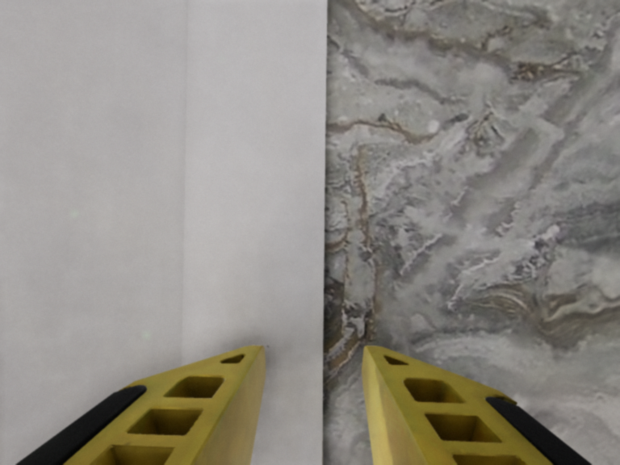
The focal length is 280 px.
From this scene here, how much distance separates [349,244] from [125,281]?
0.262ft

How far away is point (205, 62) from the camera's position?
0.10 m

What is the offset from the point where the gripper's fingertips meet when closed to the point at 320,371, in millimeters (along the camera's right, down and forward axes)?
(2, 14, 19)

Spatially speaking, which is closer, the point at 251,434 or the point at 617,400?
the point at 251,434

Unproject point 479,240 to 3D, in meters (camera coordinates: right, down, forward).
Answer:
(0.068, 0.003, 0.115)

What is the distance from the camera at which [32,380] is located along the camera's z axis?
0.08 m

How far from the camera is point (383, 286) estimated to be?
0.379 feet

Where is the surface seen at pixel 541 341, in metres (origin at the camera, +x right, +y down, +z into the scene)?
(0.092, 0.044, 0.113)

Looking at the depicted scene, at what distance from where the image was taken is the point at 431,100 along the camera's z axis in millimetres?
117

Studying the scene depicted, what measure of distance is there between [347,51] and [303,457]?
163mm

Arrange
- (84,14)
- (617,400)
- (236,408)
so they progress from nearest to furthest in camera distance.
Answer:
(236,408) < (84,14) < (617,400)

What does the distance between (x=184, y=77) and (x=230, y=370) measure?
9.8cm

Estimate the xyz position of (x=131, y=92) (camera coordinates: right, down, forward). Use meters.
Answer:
(-0.058, -0.046, 0.092)

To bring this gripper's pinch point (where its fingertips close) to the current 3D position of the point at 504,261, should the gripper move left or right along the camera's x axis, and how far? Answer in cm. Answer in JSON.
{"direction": "right", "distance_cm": 7.6}

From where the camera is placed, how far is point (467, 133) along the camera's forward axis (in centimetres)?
11.6

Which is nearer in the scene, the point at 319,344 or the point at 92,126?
the point at 92,126

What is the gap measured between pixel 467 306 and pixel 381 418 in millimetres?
66

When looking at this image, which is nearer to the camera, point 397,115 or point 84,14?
point 84,14

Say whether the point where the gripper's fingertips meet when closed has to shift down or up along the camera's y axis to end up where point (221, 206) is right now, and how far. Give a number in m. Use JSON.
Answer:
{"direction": "up", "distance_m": 0.051}

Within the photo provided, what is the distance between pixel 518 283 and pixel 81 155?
6.33 inches

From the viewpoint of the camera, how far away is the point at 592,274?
11.3 centimetres

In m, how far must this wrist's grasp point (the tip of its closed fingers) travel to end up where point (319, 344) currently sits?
0.02

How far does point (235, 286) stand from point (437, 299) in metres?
0.08

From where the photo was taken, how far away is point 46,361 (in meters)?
0.08

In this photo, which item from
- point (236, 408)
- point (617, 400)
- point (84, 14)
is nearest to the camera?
point (236, 408)

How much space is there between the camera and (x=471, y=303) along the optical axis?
0.374 feet

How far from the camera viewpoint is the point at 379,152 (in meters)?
0.12
